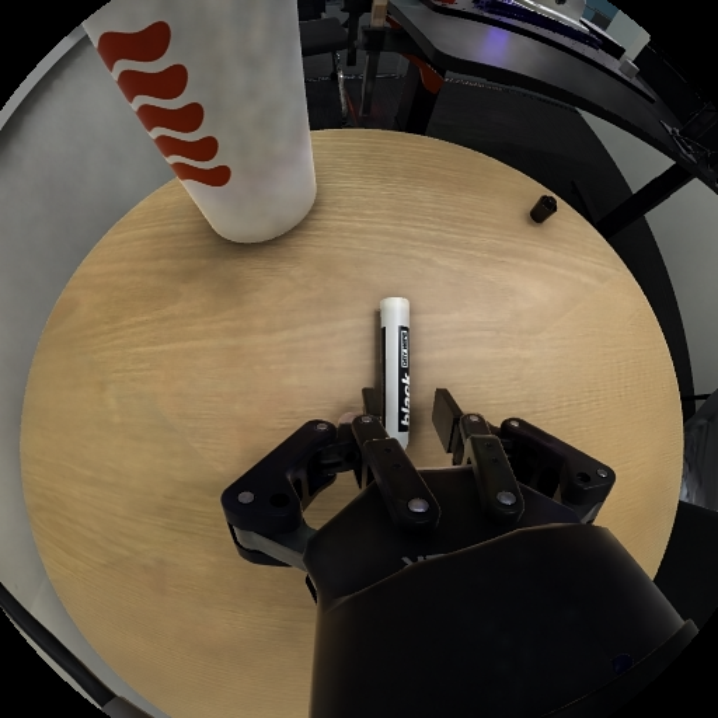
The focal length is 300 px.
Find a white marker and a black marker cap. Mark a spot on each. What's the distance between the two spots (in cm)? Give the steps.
White marker: pixel (398, 370), depth ≈ 17.5 cm
Black marker cap: pixel (540, 216), depth ≈ 20.8 cm
Offset across the image ≈ 18.8 cm
Depth offset = 20.8 - 17.5 = 3.3 cm
Distance = sqrt(offset across the image^2 + depth offset^2) = sqrt(18.8^2 + 3.3^2) = 19.1 cm
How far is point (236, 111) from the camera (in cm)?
9.0
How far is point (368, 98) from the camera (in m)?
0.341
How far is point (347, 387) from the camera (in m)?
0.190
